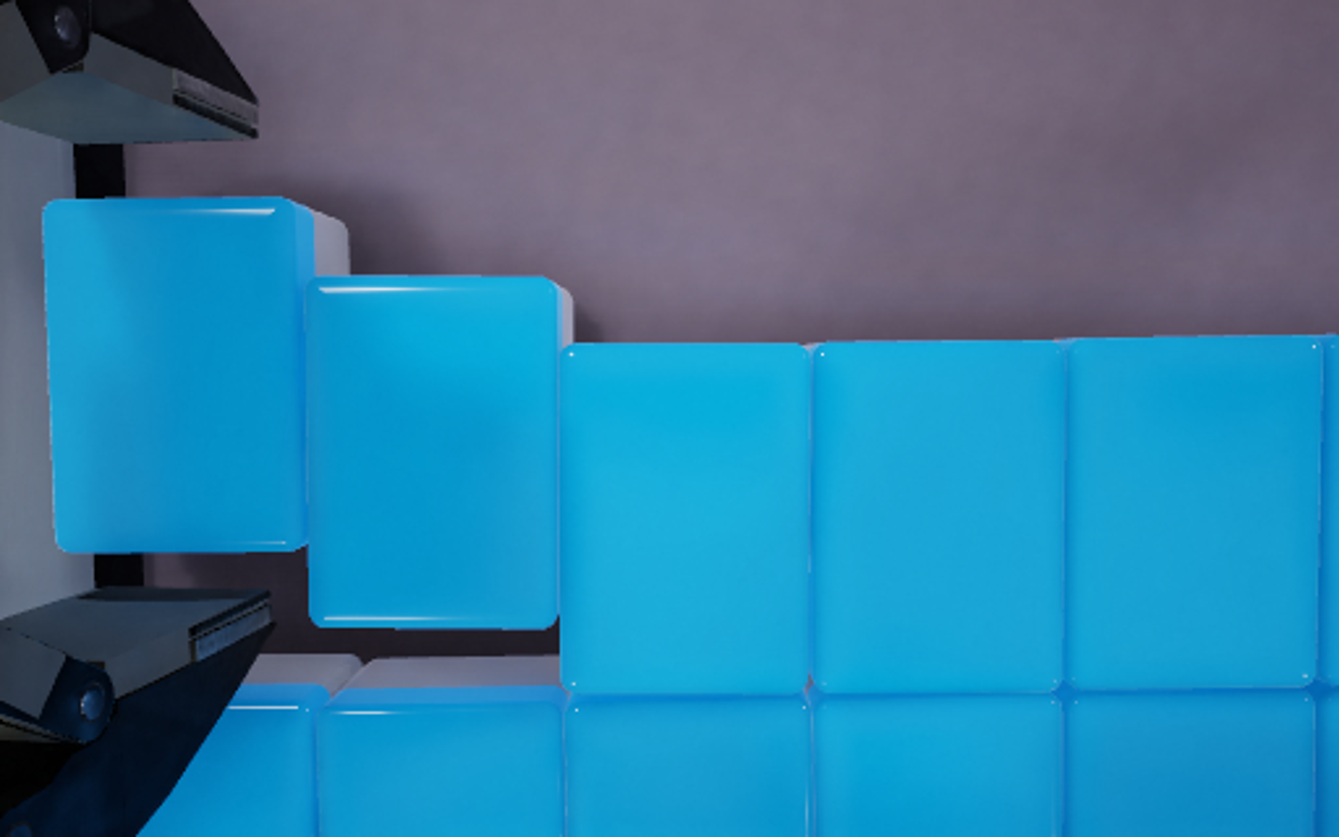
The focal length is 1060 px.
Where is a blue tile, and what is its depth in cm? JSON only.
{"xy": [207, 414], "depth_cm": 15.2}
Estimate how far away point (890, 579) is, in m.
0.15
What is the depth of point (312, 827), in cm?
15.6
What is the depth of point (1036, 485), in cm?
15.1
